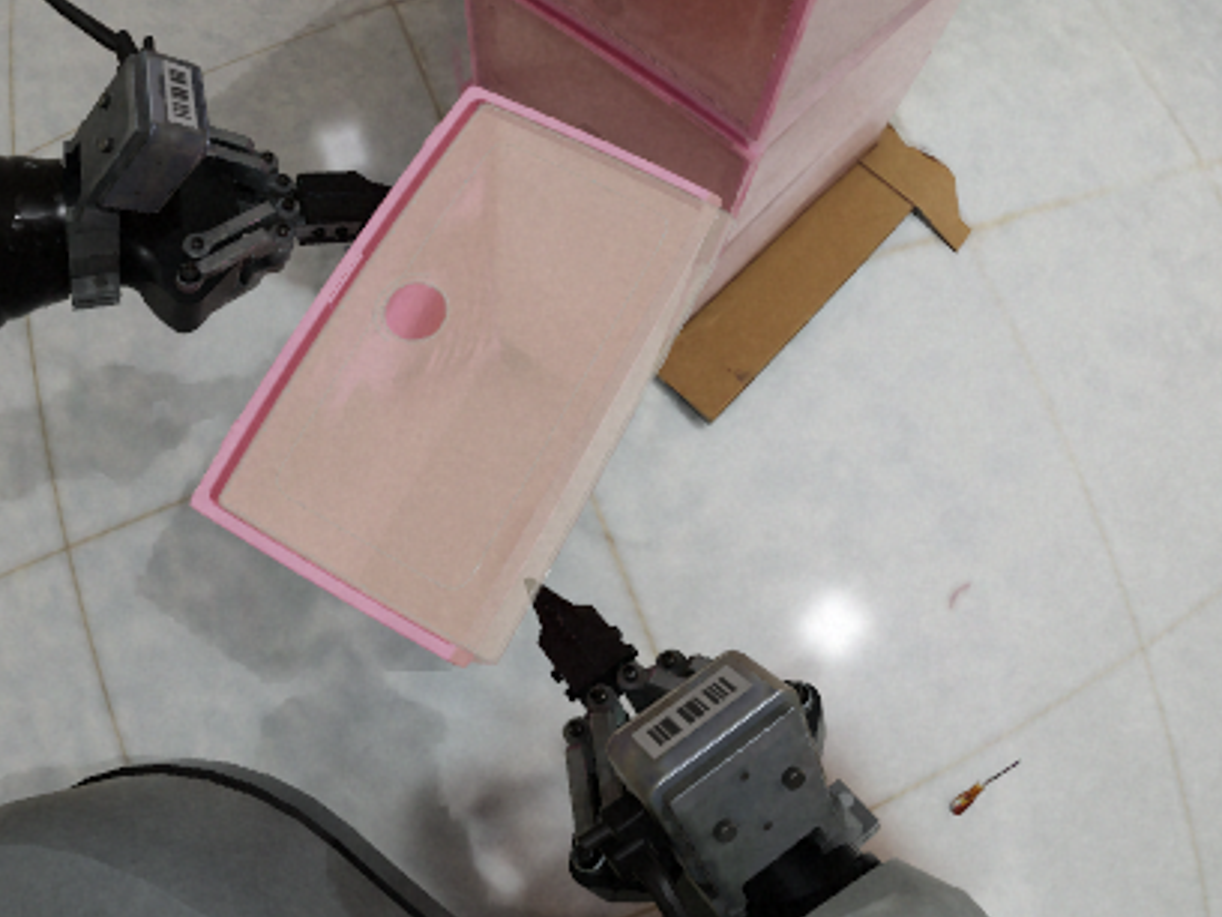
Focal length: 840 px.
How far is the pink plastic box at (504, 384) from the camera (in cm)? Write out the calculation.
Real size ≈ 12.4 cm
Edge pixels: (326, 284), (616, 447)
Size in the image = √((616 - 326)² + (447 - 284)²) = 333 px
Depth = focal length · real size / size in the image = 840 · 12.4 / 333 = 31.3 cm
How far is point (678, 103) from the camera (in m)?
0.38
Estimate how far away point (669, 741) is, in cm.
17.8
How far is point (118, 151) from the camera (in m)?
0.23
